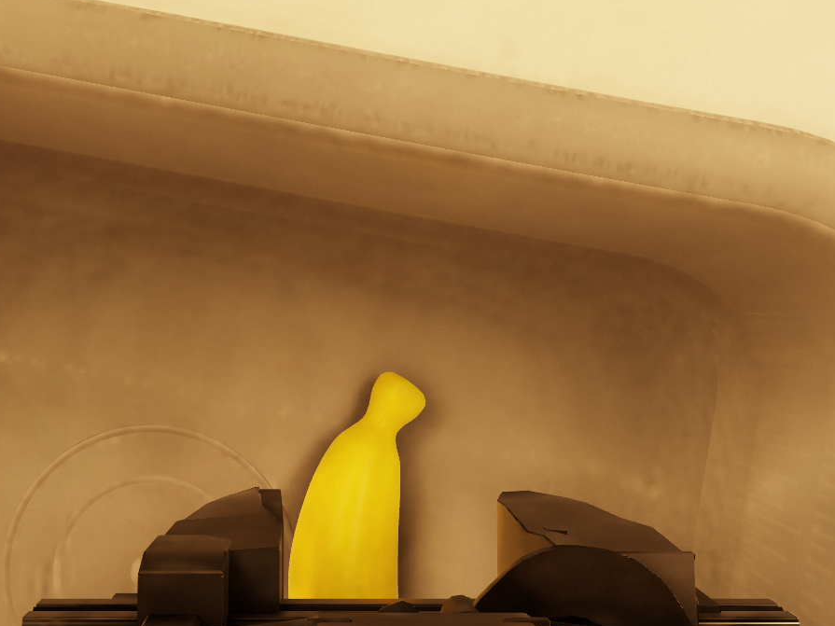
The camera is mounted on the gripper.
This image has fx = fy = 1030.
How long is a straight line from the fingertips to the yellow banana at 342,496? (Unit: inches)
0.8 in
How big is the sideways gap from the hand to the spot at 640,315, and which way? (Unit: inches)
2.1 in right
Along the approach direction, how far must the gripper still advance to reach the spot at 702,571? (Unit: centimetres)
2.7 cm
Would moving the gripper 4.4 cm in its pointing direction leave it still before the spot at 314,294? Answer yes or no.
no
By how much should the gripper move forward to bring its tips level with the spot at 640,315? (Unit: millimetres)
32 mm
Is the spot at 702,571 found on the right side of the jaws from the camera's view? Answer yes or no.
yes
